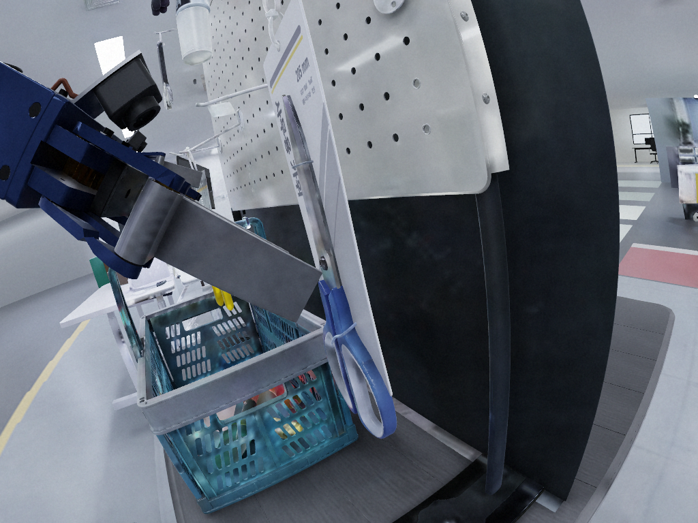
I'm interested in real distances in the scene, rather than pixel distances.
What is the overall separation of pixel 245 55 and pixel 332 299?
1.267 ft

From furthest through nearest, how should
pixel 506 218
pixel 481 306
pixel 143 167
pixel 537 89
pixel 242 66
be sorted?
pixel 242 66
pixel 481 306
pixel 506 218
pixel 537 89
pixel 143 167

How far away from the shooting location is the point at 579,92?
0.433 feet

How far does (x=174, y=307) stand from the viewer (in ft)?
1.610

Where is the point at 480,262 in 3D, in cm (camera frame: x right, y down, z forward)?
(9.7, 0.1, 23.5)

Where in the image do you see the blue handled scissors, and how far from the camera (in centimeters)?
[337, 263], 14.8 centimeters

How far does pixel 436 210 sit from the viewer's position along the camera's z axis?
25.8 centimetres

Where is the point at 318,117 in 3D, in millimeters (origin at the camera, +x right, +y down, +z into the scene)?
(-11, -52, 115)

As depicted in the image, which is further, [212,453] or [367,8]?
[212,453]

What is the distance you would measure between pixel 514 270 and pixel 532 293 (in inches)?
0.78

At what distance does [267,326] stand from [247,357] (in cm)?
10.2

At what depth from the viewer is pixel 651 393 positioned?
10.46 inches

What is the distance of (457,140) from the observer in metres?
0.172

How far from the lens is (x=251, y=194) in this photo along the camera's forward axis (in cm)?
51.1

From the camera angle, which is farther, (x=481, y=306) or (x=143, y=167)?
(x=481, y=306)

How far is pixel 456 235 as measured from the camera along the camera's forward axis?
0.248 meters

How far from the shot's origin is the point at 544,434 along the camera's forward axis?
213mm

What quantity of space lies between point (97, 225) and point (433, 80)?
0.179 m

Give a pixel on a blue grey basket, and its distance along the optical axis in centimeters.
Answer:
[300, 361], 30.1 centimeters
